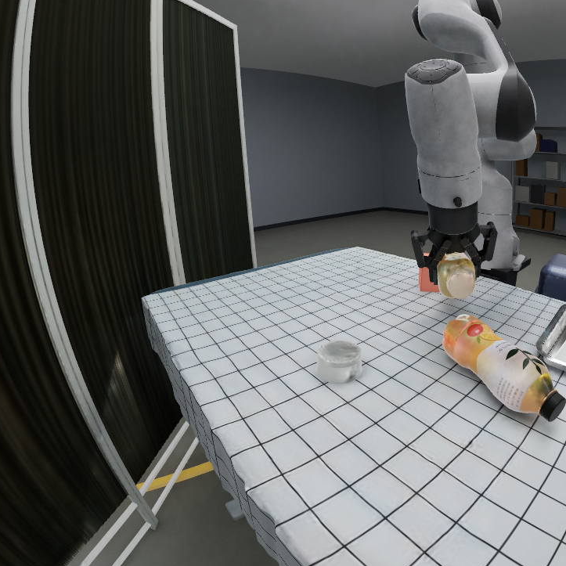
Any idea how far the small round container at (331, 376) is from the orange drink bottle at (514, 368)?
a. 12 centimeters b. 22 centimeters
b
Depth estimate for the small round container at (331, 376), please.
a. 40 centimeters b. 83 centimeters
a
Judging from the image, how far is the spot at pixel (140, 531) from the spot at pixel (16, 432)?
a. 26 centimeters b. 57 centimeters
b
